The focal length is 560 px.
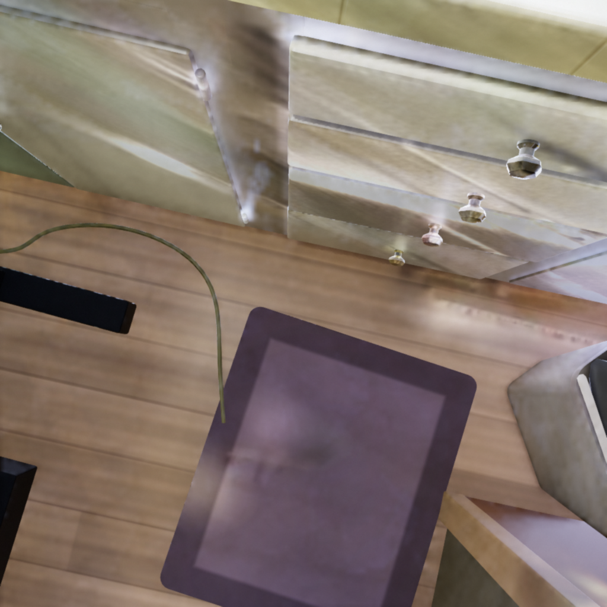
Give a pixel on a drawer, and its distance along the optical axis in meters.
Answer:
[357, 94], 0.458 meters

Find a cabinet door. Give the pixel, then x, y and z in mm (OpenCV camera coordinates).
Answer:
[152,131], at (-182, -208, 680)

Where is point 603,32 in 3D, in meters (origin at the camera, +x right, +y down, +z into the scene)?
(0.174, -0.157, 0.327)

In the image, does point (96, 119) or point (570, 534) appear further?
point (570, 534)

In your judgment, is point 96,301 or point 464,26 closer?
point 464,26

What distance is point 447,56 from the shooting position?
0.404m

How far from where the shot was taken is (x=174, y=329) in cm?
122.3

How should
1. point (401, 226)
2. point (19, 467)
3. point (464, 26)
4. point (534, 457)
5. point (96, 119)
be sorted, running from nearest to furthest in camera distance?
point (464, 26) < point (96, 119) < point (401, 226) < point (19, 467) < point (534, 457)

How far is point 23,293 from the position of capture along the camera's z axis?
43.14 inches

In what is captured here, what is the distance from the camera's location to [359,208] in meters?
0.793

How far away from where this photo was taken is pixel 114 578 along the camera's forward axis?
3.865 ft

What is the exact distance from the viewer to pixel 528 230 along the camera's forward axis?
2.395 feet

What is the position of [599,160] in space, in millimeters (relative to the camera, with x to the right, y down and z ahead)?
(255, -123, 486)

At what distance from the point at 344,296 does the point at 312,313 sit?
80 mm

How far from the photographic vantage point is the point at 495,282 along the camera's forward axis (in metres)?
1.254

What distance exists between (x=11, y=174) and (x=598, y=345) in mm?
1204

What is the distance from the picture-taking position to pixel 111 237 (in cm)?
123.5

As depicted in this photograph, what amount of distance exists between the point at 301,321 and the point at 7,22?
83.2cm

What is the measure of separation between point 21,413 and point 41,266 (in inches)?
12.47
